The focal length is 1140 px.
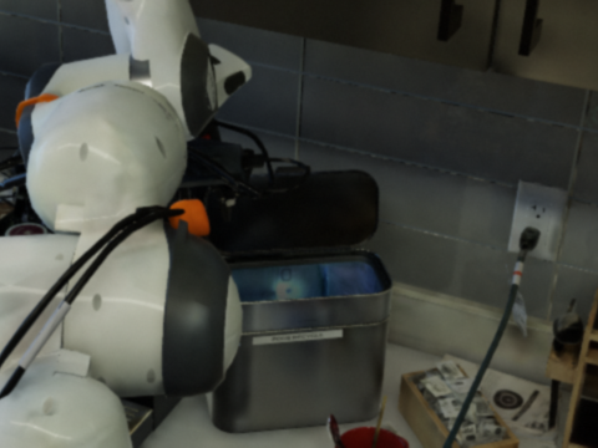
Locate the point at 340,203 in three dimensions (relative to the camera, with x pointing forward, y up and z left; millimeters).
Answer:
(1571, 28, -58)

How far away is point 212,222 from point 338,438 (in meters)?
0.347

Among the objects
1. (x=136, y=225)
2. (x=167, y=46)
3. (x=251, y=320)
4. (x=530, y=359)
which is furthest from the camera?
(x=530, y=359)

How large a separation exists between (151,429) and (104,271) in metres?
0.858

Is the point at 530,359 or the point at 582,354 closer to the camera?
the point at 582,354

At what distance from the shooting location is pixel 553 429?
1588mm

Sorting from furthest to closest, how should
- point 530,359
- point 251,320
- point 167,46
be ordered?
1. point 530,359
2. point 251,320
3. point 167,46

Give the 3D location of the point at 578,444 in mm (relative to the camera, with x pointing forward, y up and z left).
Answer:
(1567, -304, -385)

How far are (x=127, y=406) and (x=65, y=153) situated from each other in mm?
830

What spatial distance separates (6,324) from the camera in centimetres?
72.0

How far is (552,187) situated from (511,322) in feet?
0.738

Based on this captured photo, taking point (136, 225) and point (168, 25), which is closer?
point (136, 225)

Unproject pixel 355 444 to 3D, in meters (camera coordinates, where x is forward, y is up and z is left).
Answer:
(1.419, -0.275, -0.071)

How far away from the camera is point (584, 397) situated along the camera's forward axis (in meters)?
1.677

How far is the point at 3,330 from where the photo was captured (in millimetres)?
720

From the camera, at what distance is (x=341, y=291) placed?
1606 mm

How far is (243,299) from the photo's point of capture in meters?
1.587

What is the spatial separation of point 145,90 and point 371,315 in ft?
2.339

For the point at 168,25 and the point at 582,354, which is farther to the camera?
the point at 582,354

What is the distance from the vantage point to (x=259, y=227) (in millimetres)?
1557

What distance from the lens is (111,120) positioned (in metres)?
0.783

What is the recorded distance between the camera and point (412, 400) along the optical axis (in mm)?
1573

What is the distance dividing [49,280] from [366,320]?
32.69 inches
